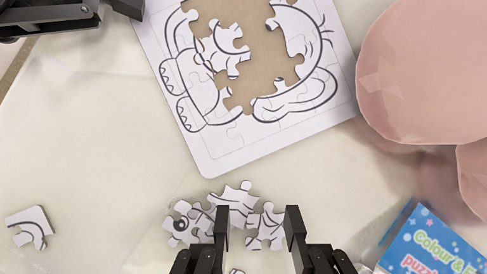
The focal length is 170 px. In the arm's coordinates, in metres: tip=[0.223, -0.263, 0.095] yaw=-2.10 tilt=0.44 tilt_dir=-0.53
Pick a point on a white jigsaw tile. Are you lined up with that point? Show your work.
White jigsaw tile: pixel (262, 223)
Where the gripper would land: (254, 198)
Gap right in the picture ~ 0.006 m
Gap up in the picture ~ -0.018 m
Picture right, in the arm's axes = (cos(yaw), sin(yaw)) = (cos(-2.10), sin(-2.10)) = (-0.505, -0.863)
Picture up, in the arm's axes = (-sin(yaw), cos(yaw)) = (0.863, -0.505)
Move = gap right * picture right + gap up * picture up = 0.006 * (-0.505, -0.863) + (-0.018) * (0.863, -0.505) = (-0.019, 0.004) m
New position = tip + move = (0.223, -0.263) + (-0.019, 0.004) = (0.204, -0.259) m
Distance to move = sqrt((-0.019)**2 + 0.004**2) = 0.019 m
Lined up (within 0.02 m)? 0.019 < 0.02, so yes
